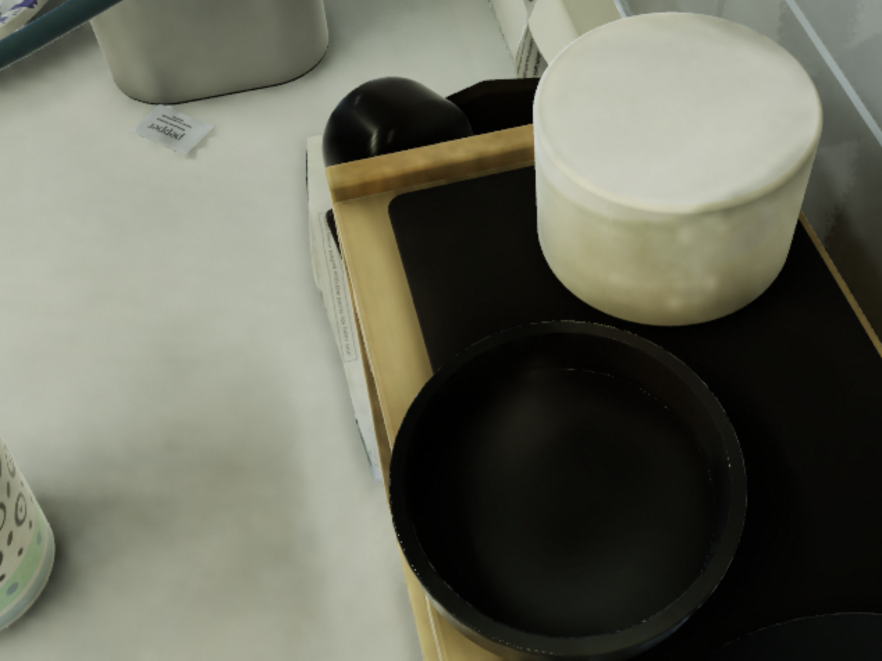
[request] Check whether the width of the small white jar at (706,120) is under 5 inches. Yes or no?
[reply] yes
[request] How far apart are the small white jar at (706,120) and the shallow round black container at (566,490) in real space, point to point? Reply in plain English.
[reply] That's roughly 3.3 inches.
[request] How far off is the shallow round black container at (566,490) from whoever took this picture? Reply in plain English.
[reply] 8.5 inches or so.
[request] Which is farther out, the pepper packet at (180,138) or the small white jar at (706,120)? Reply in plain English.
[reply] The pepper packet, it's more distant.
